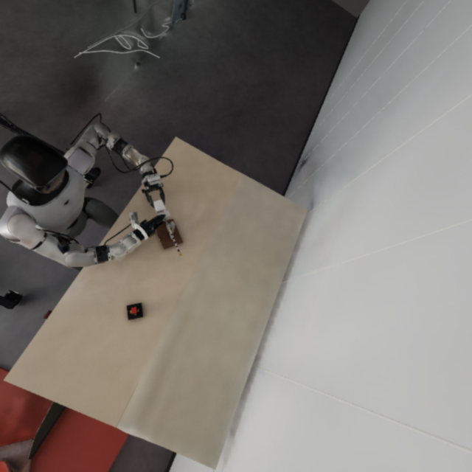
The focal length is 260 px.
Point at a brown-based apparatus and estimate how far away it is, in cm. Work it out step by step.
Pixel: (169, 237)
Endpoints: (159, 238), (178, 230)
Apparent span = √((178 - 159)² + (238 - 230)²) = 21 px
Actual span ≈ 9.0 cm
Distance = focal length × actual span / apparent span = 260 × 9.0 / 21 = 111.4 cm
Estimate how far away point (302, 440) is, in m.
0.688
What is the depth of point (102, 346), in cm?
98.7
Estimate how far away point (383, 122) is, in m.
1.211
